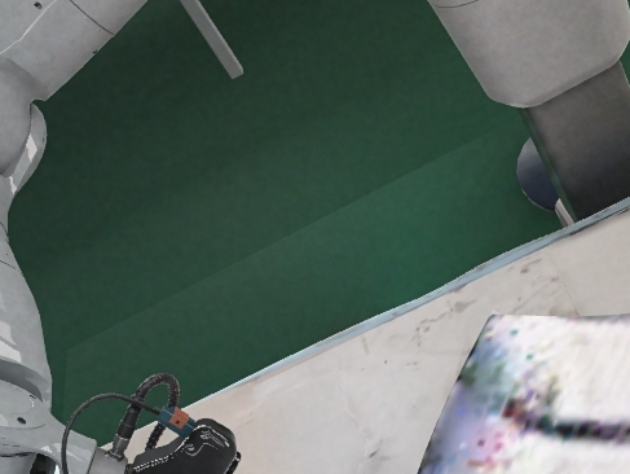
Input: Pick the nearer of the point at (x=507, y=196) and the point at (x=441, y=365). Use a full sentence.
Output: Between the point at (x=507, y=196) and the point at (x=441, y=365), the one more in the foreground is the point at (x=441, y=365).
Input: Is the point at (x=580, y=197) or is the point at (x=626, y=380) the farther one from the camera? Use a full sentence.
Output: Between the point at (x=580, y=197) and the point at (x=626, y=380), the greater distance from the camera belongs to the point at (x=580, y=197).
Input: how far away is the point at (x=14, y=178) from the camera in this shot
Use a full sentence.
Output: Looking through the camera, the point at (x=14, y=178) is about 85.2 centimetres away.
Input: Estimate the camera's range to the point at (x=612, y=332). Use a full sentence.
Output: The distance between the lens and the point at (x=612, y=332) is 81.7 centimetres.
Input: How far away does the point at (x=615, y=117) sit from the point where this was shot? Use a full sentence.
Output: The point at (x=615, y=117) sits 102.1 centimetres from the camera.
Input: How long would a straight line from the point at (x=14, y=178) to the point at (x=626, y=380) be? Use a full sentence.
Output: The 3D distance between the point at (x=14, y=178) and the point at (x=626, y=380) comes to 49.5 centimetres.
